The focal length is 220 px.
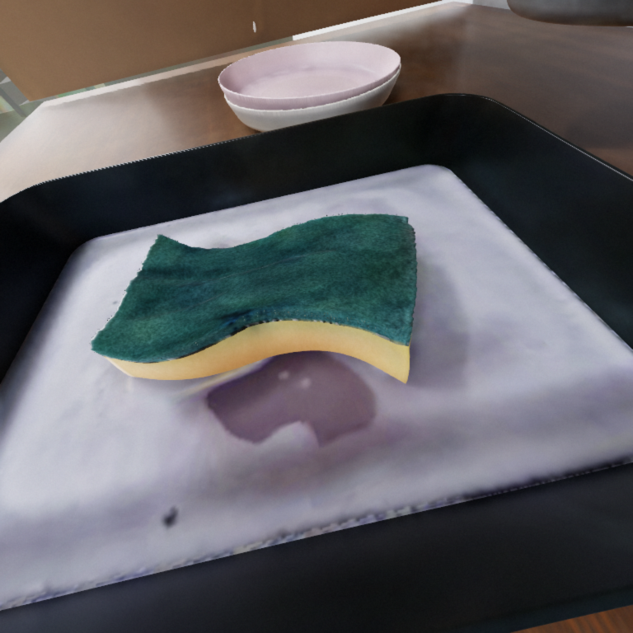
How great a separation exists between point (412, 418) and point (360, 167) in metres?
0.149

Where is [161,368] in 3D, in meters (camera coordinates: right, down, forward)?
(-0.057, 0.019, 0.082)

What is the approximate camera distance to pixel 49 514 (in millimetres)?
73

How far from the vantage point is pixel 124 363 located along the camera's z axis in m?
0.081

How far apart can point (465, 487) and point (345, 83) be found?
0.364 meters

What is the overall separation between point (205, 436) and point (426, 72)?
1.390 ft

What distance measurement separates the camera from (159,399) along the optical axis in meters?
0.088

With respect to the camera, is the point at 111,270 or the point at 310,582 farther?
the point at 111,270

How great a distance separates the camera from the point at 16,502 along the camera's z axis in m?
0.076

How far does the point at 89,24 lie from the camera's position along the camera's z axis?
1.120ft

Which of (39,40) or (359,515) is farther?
(39,40)

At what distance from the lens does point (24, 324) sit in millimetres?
113

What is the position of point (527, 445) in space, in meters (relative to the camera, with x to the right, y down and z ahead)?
(0.064, 0.039, 0.068)

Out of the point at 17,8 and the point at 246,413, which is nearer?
the point at 246,413

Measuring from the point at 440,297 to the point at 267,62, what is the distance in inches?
14.65

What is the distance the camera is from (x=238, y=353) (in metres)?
0.085

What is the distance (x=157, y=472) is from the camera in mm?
76
